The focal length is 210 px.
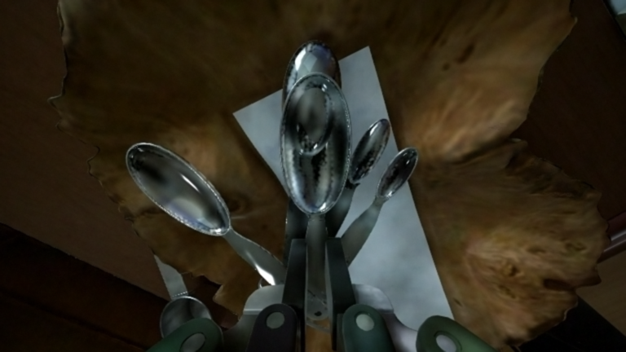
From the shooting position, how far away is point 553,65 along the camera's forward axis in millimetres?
121

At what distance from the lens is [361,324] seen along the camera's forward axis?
2.13 inches

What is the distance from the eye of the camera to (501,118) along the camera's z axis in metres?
0.09

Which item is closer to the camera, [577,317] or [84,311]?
[577,317]

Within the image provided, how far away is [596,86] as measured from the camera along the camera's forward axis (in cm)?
12.5

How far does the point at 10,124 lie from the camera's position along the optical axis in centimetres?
15.0

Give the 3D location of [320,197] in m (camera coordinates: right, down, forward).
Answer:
(0.003, 0.009, 0.090)

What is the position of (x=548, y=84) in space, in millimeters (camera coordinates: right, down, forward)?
(142, -55, 126)

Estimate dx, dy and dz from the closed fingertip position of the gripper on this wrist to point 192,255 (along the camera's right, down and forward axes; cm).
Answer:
(-8.3, 1.4, 3.9)

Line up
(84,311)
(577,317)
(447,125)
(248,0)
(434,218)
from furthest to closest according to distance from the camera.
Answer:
(84,311) > (577,317) > (434,218) > (447,125) > (248,0)

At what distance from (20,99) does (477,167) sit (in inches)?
11.33

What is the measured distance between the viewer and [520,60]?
8.3cm

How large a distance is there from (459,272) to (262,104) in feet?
0.60

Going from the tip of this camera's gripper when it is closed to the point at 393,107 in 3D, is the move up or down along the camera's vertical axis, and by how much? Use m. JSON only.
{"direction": "up", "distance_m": 0.076}

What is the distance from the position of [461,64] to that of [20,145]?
0.30 m

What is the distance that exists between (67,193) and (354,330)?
24.9 centimetres

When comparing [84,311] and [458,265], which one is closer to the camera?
[458,265]

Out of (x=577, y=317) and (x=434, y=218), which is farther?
(x=577, y=317)

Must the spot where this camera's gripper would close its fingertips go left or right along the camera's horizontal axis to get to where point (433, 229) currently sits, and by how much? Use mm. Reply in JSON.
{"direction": "right", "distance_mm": 86}

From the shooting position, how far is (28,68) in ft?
0.44

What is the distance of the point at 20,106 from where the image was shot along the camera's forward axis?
144 mm

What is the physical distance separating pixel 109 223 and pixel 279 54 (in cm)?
21.4

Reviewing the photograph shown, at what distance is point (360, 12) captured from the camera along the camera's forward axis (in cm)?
8.0

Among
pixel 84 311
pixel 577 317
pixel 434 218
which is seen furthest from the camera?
pixel 84 311

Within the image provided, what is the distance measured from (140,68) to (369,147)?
0.352 feet

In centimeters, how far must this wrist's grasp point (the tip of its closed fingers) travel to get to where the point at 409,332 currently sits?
5.1

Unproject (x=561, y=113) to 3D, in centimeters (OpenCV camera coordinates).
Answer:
(15.8, -4.0, 13.2)
